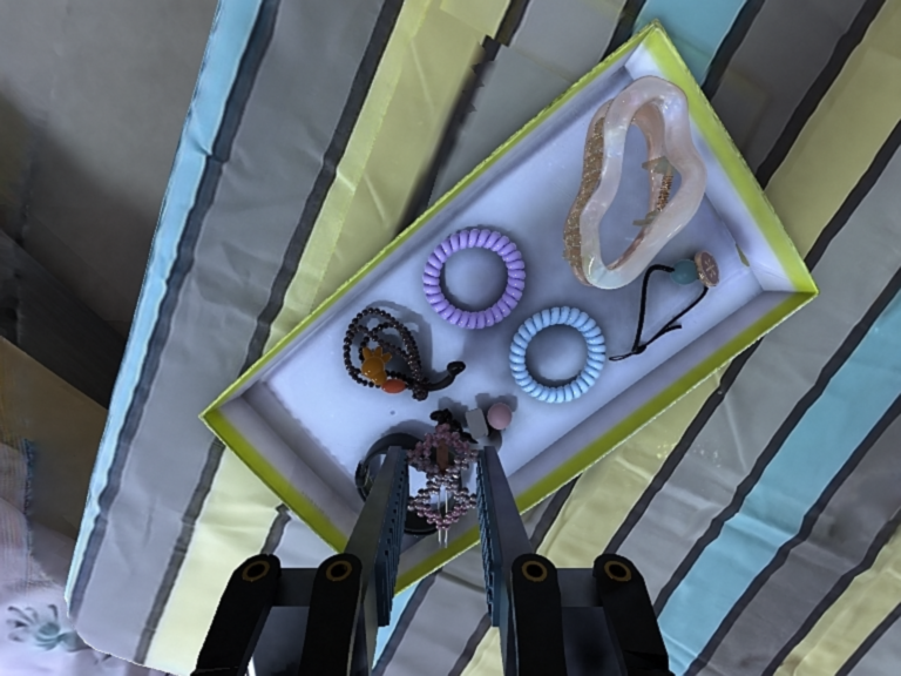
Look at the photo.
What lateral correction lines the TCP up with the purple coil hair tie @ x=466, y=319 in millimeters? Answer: right 12
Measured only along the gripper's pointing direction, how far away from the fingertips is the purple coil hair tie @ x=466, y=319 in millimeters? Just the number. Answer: 67
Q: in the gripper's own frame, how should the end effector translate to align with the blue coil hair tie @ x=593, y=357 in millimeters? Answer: right 84, up 30
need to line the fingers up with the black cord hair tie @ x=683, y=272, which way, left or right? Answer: right
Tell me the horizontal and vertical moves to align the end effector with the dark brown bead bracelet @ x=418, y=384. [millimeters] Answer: left 15, up 16
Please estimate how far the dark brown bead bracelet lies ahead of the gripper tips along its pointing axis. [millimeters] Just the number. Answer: 63
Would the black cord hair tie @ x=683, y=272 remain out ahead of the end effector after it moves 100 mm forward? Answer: no
